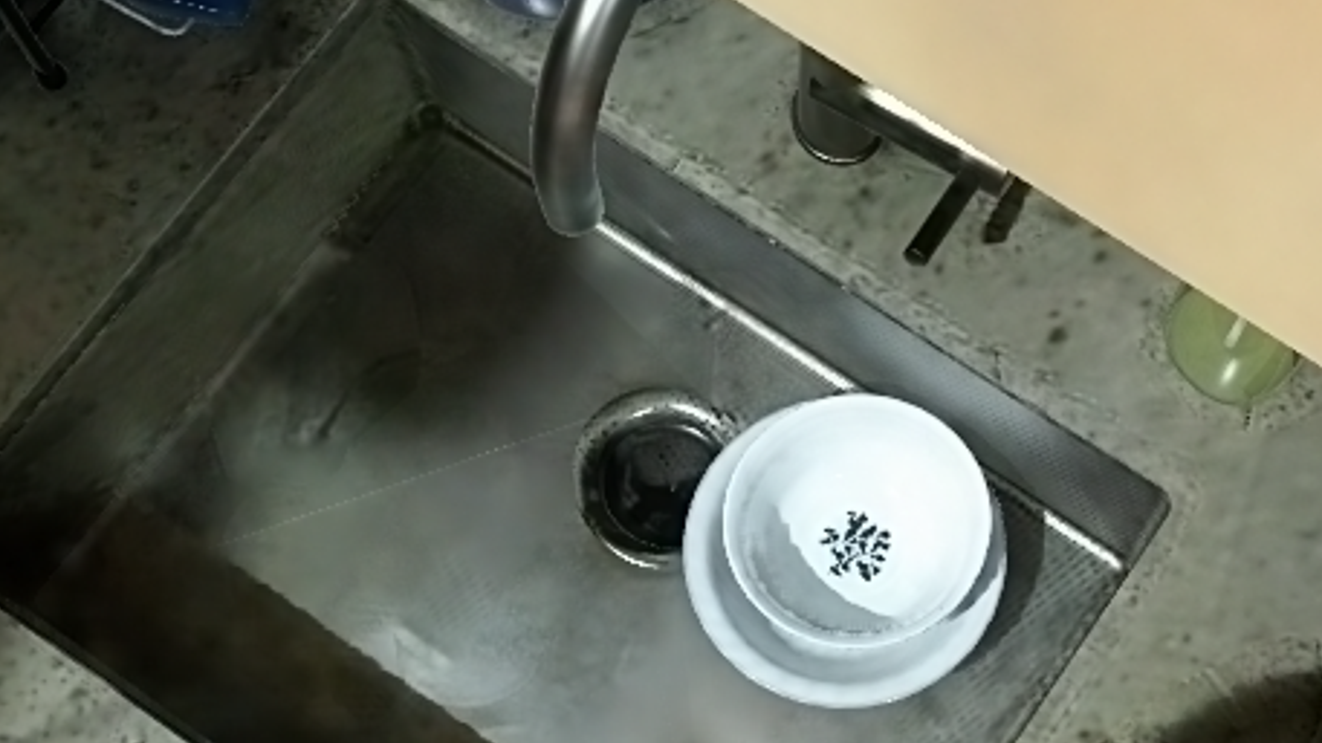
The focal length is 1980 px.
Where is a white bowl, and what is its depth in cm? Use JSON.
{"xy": [808, 524], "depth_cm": 115.3}
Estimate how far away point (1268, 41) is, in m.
0.322
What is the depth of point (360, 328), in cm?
119.3
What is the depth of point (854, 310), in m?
1.073
